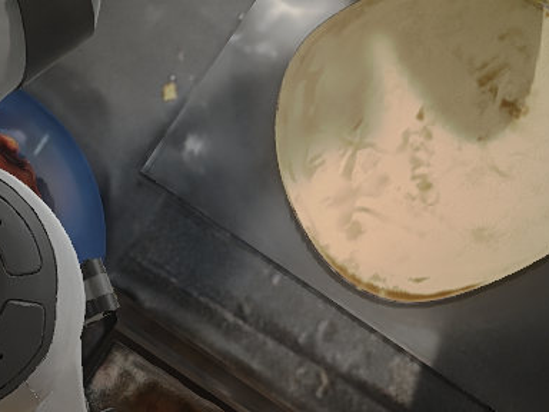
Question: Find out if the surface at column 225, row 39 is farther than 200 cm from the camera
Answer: Nope

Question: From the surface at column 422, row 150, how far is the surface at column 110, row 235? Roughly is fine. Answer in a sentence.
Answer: The estimated distance from the surface at column 110, row 235 to the surface at column 422, row 150 is 23 cm.

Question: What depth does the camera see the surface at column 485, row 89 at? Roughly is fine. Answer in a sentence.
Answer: Relative to the camera, the surface at column 485, row 89 sits at a depth of 99 cm.

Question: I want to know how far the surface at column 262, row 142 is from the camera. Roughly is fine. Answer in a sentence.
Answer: The estimated depth of the surface at column 262, row 142 from the camera is 96 cm.

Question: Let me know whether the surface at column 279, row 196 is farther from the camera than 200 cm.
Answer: Nope

